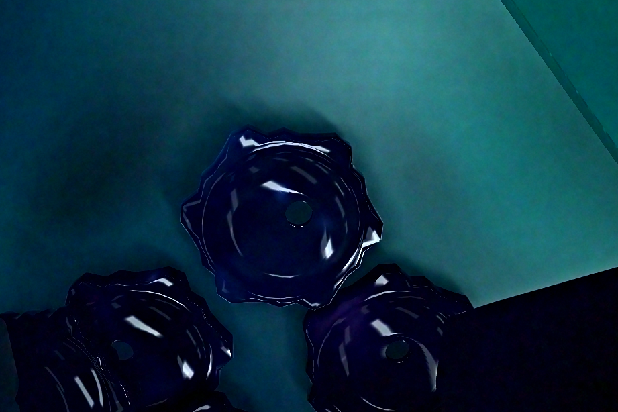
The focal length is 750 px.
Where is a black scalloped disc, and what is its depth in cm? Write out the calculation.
Location: (239, 235)
Opposite edges: (180, 208), (383, 225)
Size in the image = sqrt((383 - 180)**2 + (225 - 208)**2) = 204 px
True size ~ 4.9 cm
Depth = focal length * true size / size in the image = 750 * 4.9 / 204 = 18.0 cm
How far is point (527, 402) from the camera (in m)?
0.065
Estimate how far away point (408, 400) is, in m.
0.189
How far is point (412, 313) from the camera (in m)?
0.184
